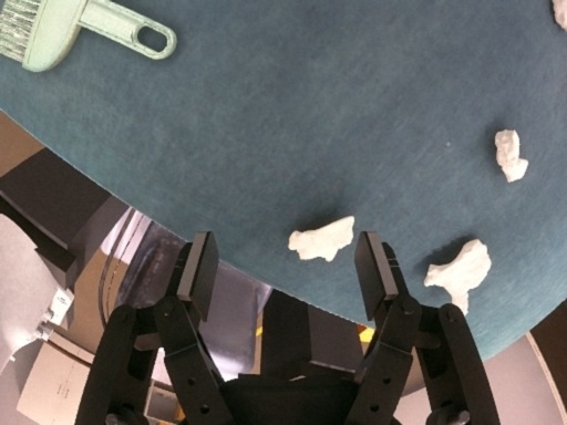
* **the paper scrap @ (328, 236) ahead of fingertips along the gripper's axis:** 3.9 centimeters
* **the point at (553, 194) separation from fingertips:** 31.4 centimeters
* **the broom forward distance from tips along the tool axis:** 6.7 centimeters
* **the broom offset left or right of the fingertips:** Left by 12.0 centimeters
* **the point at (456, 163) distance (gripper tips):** 14.6 centimeters
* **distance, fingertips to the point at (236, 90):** 9.3 centimeters
